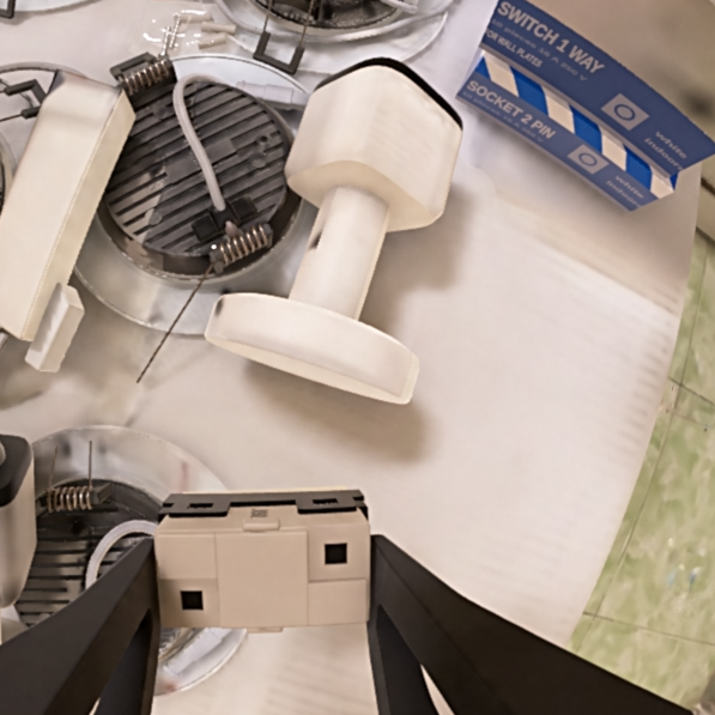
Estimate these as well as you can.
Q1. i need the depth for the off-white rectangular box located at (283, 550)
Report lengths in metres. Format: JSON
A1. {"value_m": 0.096}

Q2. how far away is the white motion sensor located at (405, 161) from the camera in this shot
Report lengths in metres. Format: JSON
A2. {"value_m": 0.165}

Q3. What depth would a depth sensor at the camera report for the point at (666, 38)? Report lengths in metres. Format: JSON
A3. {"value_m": 0.140}

